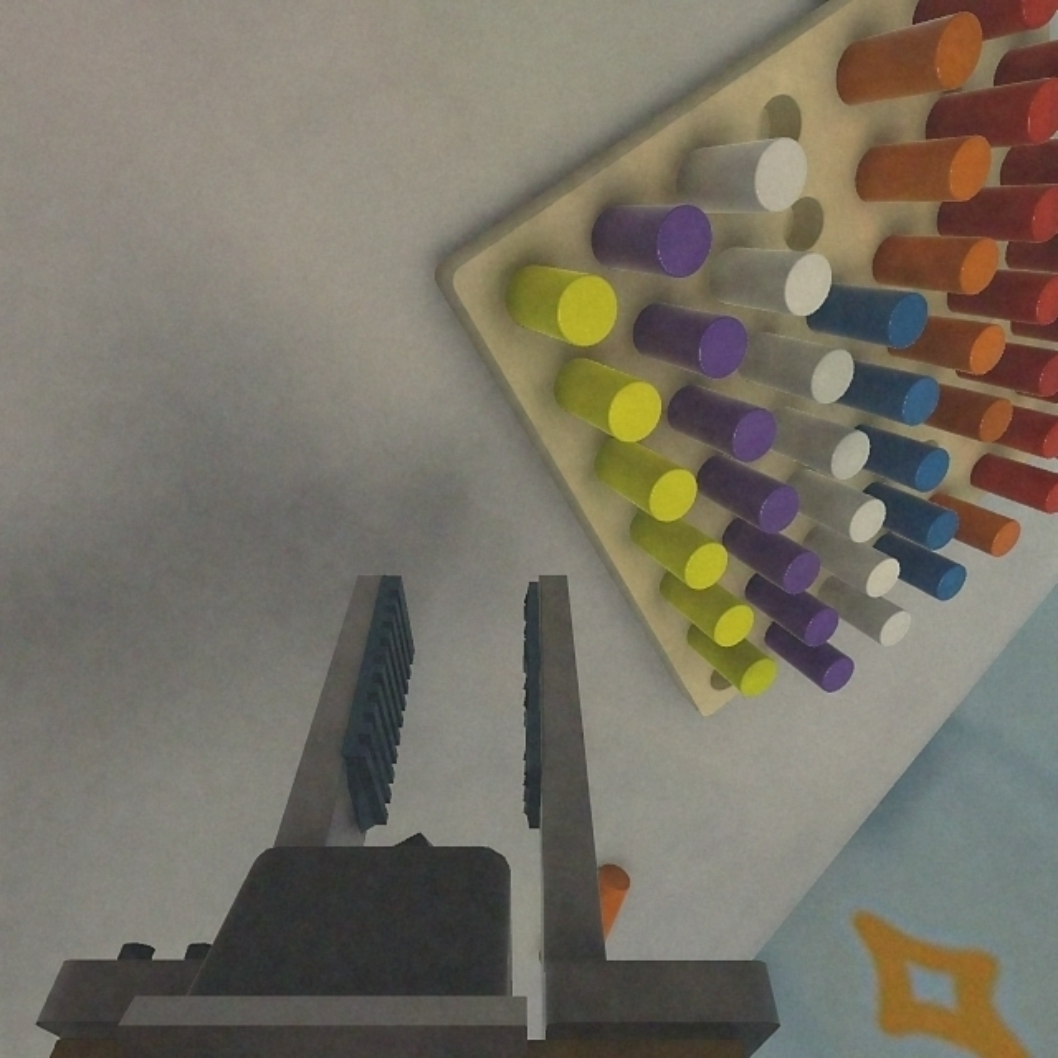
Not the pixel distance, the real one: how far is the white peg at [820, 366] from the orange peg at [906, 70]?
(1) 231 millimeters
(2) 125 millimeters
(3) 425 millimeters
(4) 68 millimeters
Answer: (4) 68 millimeters
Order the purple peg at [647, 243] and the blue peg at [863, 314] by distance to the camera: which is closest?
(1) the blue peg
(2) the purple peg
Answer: (2) the purple peg
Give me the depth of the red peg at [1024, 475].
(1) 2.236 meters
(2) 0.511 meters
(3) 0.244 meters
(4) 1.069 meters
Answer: (3) 0.244 meters
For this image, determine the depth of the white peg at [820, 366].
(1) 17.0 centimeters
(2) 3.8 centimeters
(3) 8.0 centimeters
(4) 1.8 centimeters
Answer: (1) 17.0 centimeters
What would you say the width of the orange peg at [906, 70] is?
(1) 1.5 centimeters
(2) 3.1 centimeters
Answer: (1) 1.5 centimeters
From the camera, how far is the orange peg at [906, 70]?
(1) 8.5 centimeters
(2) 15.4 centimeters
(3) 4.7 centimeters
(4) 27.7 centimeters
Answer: (2) 15.4 centimeters
